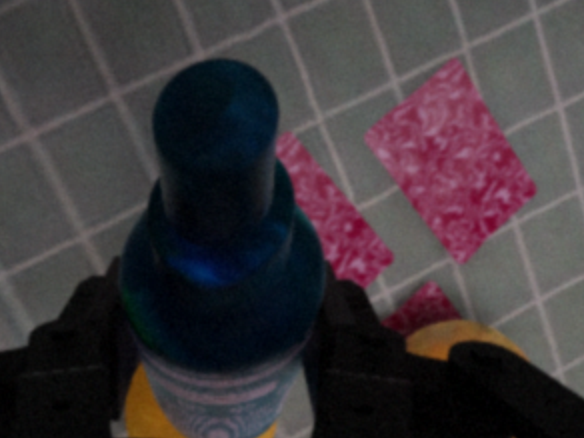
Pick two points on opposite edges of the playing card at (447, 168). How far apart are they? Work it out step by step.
True span: about 5.6 cm
Endpoints: (408, 198), (499, 130)
Apparent span = sqrt((499 - 408)^2 + (198 - 130)^2) = 114 px
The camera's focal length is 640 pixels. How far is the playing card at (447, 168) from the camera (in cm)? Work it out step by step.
Depth = focal length * true span / apparent span = 640 * 5.6 / 114 = 31.4 cm
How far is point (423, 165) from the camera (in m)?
0.302
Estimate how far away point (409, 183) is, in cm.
30.2
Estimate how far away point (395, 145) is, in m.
0.297
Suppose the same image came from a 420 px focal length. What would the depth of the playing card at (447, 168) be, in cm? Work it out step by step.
Depth = focal length * true span / apparent span = 420 * 5.6 / 114 = 20.6 cm
